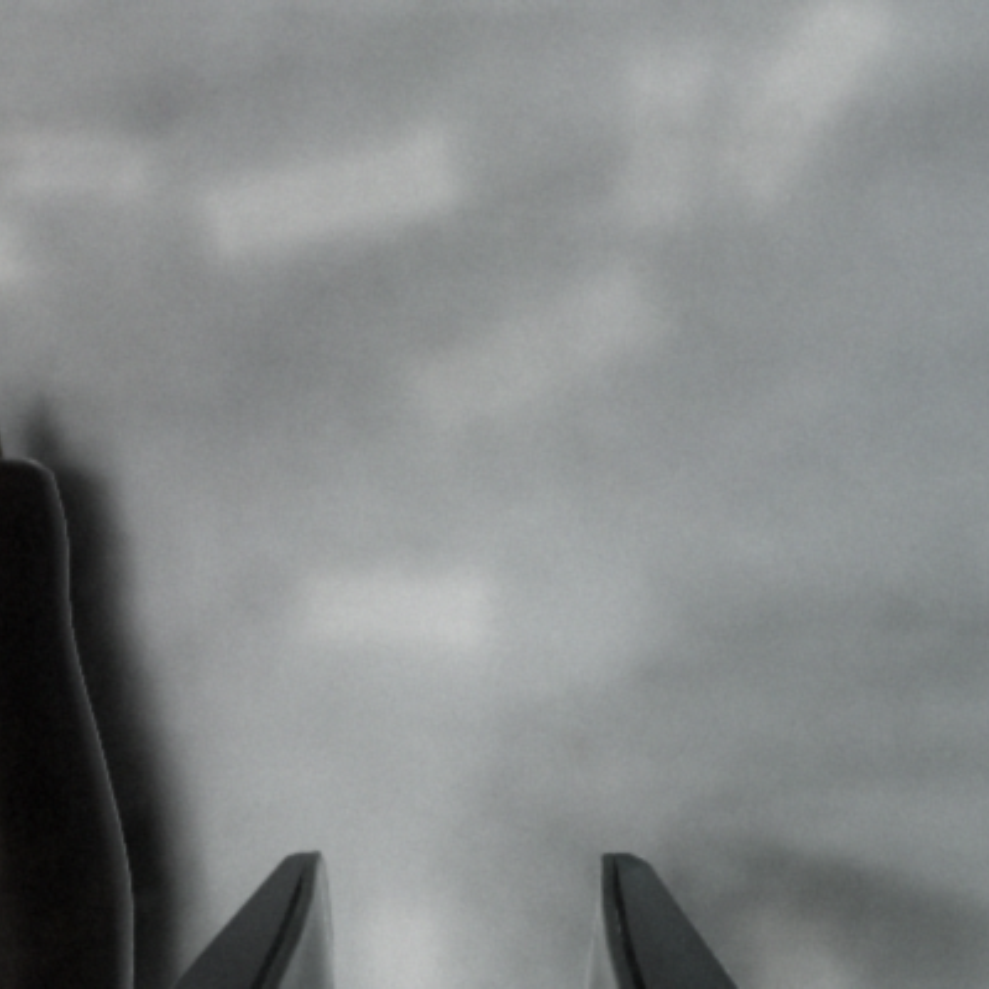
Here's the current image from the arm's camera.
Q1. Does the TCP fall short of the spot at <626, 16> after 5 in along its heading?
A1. No.

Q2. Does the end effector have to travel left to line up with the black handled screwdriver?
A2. Yes.

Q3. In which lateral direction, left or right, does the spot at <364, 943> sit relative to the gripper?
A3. Left.

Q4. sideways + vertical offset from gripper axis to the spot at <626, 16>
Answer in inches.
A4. Right by 0.7 in, up by 2.9 in.

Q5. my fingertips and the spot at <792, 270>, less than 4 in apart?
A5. Yes.

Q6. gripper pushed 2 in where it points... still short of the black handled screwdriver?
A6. No.

